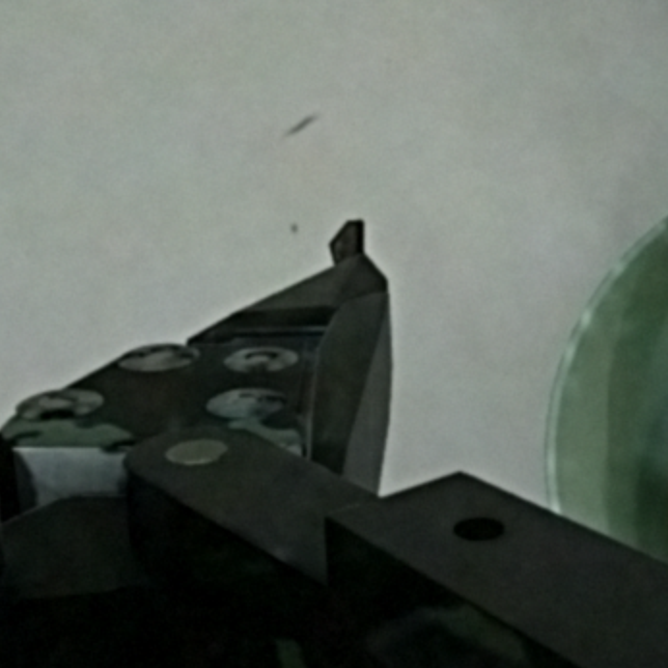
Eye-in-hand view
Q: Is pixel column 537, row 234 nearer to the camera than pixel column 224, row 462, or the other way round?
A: pixel column 224, row 462
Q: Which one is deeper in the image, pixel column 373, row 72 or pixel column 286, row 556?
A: pixel column 373, row 72
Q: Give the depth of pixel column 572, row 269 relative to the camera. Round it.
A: roughly 42 centimetres
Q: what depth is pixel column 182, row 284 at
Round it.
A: roughly 46 centimetres
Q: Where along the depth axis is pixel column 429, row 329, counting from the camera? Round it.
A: roughly 43 centimetres
